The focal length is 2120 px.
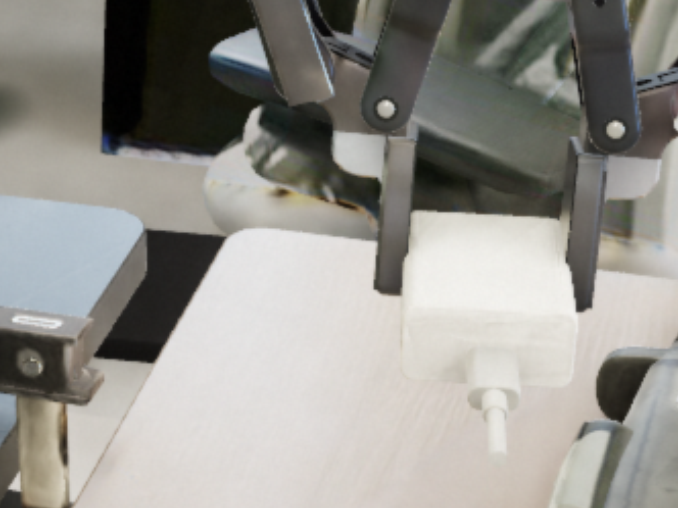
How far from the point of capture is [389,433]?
30.37 inches

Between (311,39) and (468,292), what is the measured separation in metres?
0.066

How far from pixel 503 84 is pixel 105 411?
862 mm

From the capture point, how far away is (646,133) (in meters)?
0.479

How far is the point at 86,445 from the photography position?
2.067 m

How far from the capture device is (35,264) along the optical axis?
2.839 ft

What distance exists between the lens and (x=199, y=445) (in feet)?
2.492

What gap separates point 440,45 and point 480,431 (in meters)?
0.651

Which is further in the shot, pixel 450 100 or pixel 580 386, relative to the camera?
pixel 450 100

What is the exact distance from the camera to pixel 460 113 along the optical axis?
130.3 cm

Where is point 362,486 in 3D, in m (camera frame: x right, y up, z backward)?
(0.008, -0.081, -0.740)

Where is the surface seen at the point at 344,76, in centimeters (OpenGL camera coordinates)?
(0.1, 4.0, -47.8)

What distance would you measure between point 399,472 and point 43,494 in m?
0.127

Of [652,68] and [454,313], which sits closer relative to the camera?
[454,313]

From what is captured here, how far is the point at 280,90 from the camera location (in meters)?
0.475

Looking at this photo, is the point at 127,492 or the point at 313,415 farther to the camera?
the point at 313,415

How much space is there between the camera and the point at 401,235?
1.591 ft

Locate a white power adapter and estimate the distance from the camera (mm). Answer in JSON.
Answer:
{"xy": [497, 290], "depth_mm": 470}
